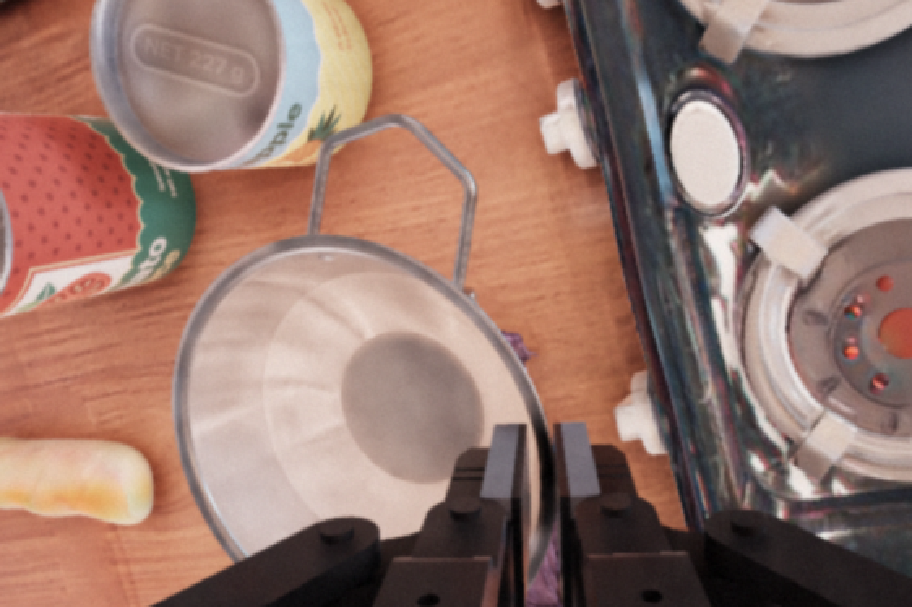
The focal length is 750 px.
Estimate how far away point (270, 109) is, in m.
0.214
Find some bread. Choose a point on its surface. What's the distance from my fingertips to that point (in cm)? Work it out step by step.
Where the fingertips would meet: at (542, 481), depth ~ 15.2 cm
Bread: at (72, 490), depth ~ 30.6 cm
Ahead = object depth - fingertip depth = 30.6 - 15.2 = 15.4 cm
Right of the fingertips ~ -18.6 cm
Down from the fingertips ~ 3.9 cm
Total distance = sqrt(ahead**2 + right**2 + down**2) = sqrt(15.4**2 + (-18.6)**2 + 3.9**2) = 24.5 cm
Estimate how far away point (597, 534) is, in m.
0.106
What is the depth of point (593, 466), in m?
0.132
